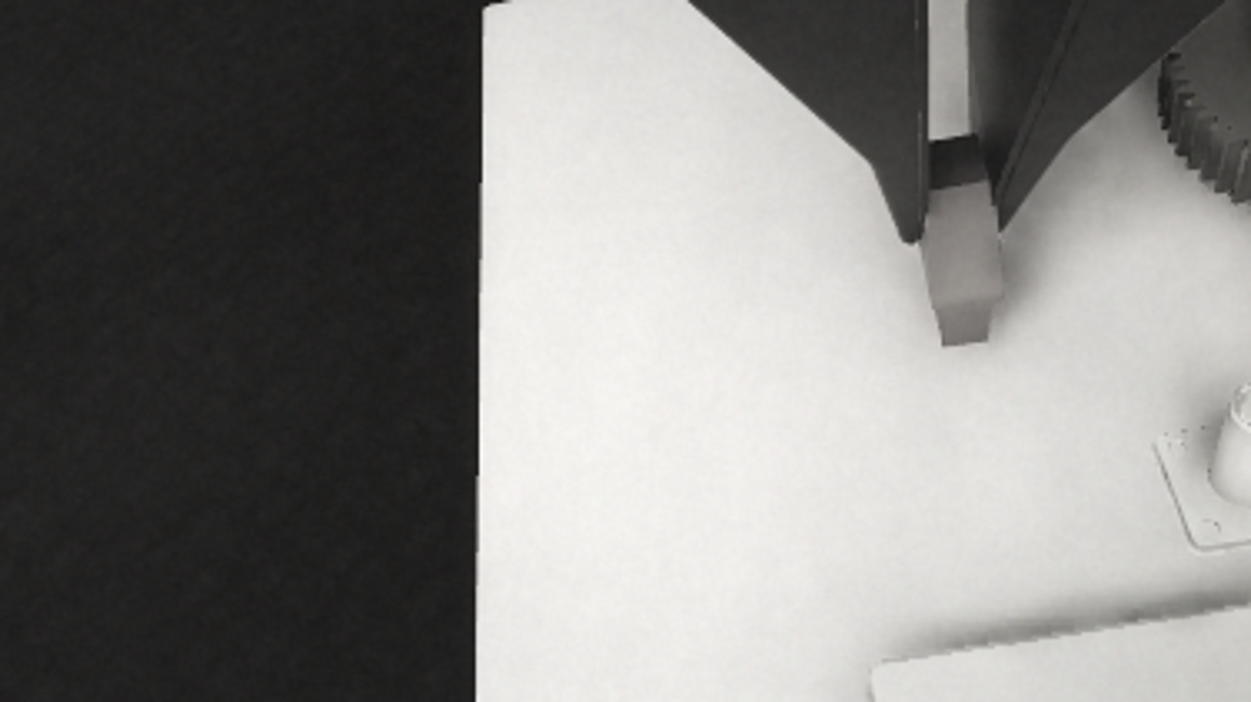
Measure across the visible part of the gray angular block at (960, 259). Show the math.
Physical size ≈ 2.9 cm
Edge pixels: (949, 136), (969, 342)
Size in the image = √((969 − 949)² + (342 − 136)²) = 207 px
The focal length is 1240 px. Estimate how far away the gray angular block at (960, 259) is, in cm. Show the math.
Depth = focal length × physical size / size in the image = 1240 × 2.9 / 207 = 17.4 cm
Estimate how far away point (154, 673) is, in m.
0.18
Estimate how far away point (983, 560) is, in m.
0.16
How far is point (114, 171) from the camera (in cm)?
25.4
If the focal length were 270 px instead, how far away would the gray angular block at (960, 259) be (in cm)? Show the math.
Depth = focal length × physical size / size in the image = 270 × 2.9 / 207 = 3.8 cm
